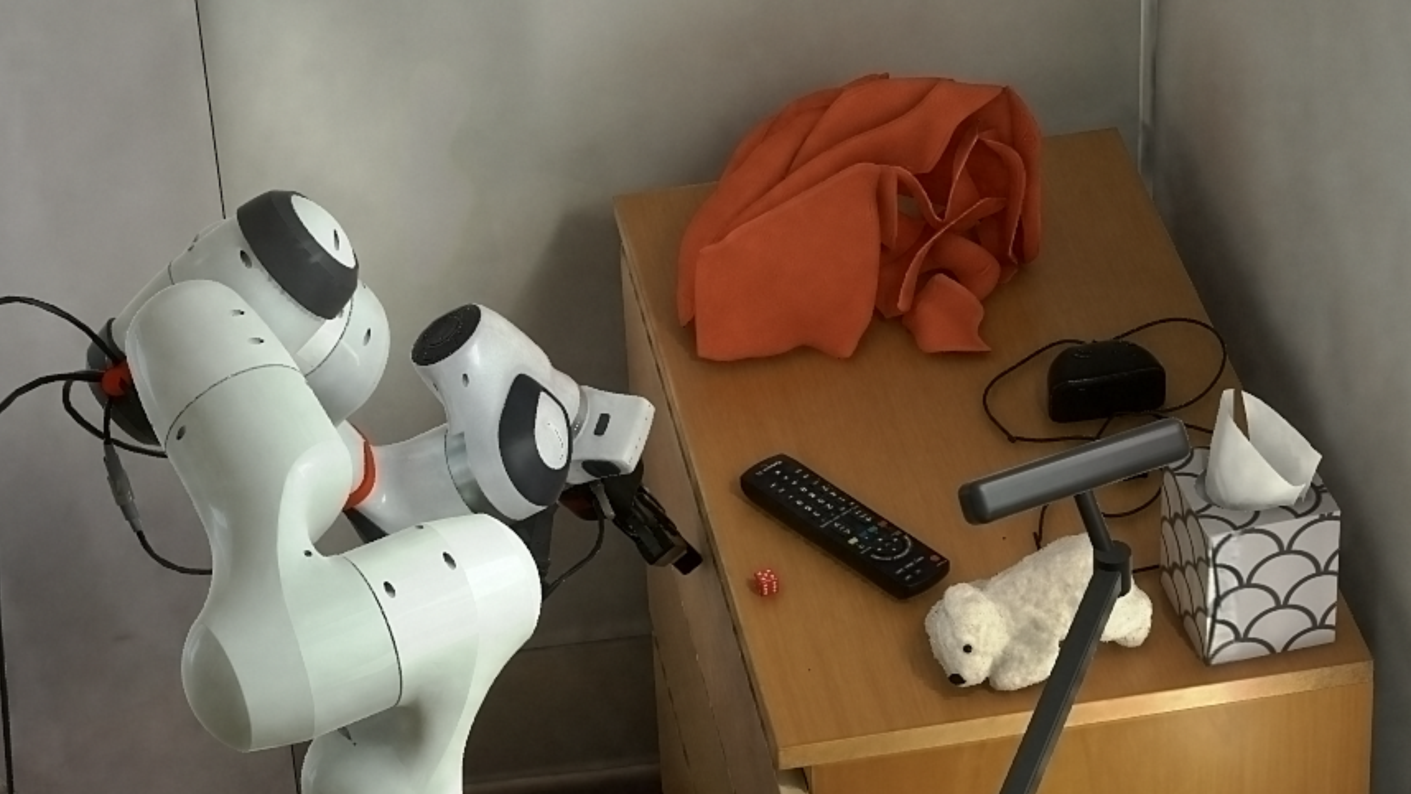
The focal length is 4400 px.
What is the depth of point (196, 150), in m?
4.024
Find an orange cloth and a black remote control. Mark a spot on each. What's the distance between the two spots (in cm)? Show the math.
Orange cloth: at (771, 267), depth ≈ 380.7 cm
Black remote control: at (845, 541), depth ≈ 357.8 cm
Gap across the image ≈ 22.9 cm
Depth gap = 380.7 - 357.8 = 22.9 cm
Distance = √(gap across the image² + depth gap²) = √(22.9² + 22.9²) = 32.4 cm
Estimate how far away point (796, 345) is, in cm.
383.7
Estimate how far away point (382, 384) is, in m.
4.264
